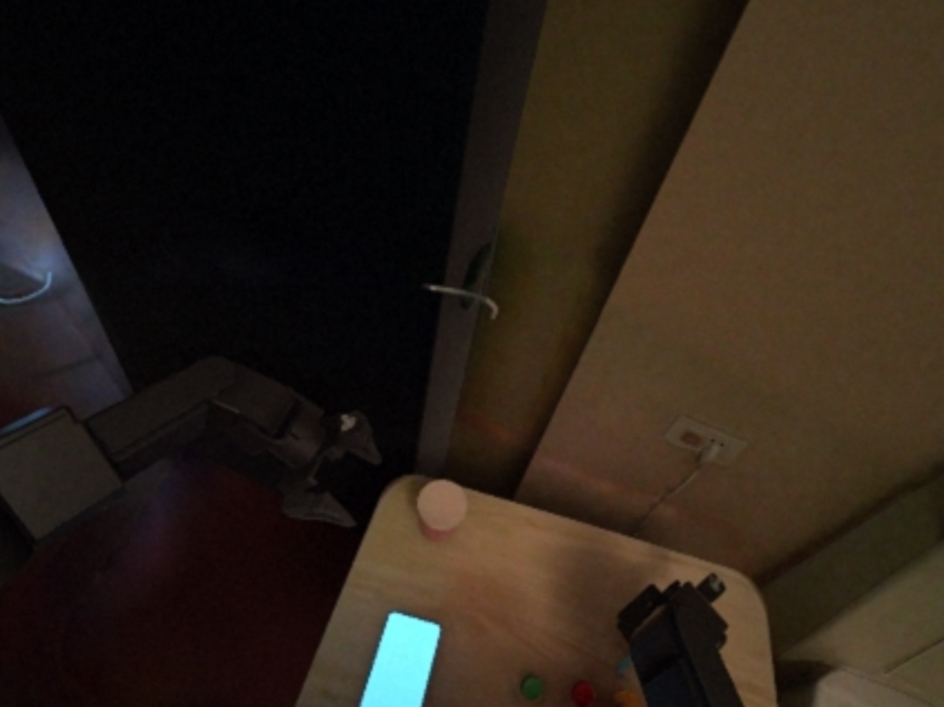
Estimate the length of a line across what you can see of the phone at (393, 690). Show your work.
True size ≈ 7.2 cm
Edges: (366, 682), (423, 699)
Size in pixels = √((423 - 366)² + (699 - 682)²) = 59 px
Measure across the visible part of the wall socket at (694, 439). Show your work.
True size ≈ 11.8 cm
Edges: (667, 427), (734, 457)
Size in pixels = √((734 - 667)² + (457 - 427)²) = 73 px
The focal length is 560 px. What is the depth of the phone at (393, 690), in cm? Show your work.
Depth = focal length · true size / size in pixels = 560 · 7.2 / 59 = 68.3 cm
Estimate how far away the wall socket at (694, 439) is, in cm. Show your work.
Depth = focal length · true size / size in pixels = 560 · 11.8 / 73 = 90.5 cm
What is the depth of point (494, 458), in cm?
140.3
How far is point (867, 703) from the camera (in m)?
0.887
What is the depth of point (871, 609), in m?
0.852
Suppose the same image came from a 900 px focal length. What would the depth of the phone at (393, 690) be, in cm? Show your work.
Depth = focal length · true size / size in pixels = 900 · 7.2 / 59 = 109.8 cm
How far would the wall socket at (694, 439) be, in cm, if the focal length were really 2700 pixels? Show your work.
Depth = focal length · true size / size in pixels = 2700 · 11.8 / 73 = 436.4 cm
